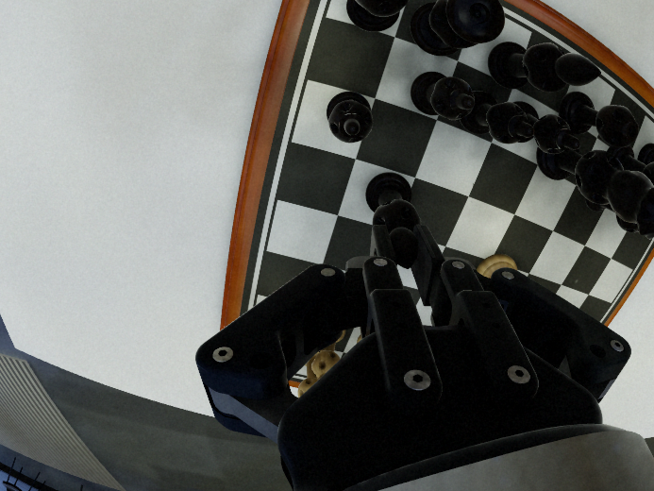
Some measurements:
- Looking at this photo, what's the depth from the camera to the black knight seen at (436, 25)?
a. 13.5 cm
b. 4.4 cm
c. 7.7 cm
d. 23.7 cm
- a
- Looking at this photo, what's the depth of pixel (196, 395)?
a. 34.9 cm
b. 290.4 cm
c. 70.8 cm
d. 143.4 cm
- a
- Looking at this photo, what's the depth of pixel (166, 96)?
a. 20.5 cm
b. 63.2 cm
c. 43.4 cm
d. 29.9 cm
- a
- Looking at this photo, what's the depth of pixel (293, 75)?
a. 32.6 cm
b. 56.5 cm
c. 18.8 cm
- c
